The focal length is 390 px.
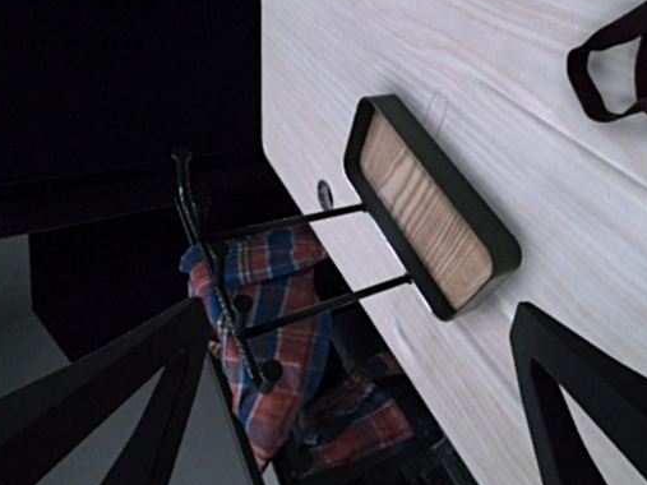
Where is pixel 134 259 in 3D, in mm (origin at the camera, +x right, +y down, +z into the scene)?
(-735, 69, 1611)

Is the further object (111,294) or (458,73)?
(111,294)

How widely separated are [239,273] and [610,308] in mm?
1082

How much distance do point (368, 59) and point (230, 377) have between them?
890mm

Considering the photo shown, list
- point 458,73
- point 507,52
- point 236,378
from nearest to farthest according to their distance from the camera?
point 507,52 < point 458,73 < point 236,378

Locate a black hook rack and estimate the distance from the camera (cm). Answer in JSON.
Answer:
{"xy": [425, 211], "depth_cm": 34.4}

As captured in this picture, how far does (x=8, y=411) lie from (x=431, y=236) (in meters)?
0.318

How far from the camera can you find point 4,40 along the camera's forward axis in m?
1.091

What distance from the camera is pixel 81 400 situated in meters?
0.071

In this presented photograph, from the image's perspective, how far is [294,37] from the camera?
0.514 metres

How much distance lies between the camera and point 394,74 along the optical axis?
34.9cm

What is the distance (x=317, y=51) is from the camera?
18.42 inches

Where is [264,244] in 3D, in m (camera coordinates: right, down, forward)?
(-0.186, 0.007, 1.297)

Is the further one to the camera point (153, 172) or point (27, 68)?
point (153, 172)

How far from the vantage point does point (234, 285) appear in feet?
3.977

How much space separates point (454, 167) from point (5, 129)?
1421mm

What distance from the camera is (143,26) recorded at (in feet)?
3.922

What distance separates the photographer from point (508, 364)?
310mm
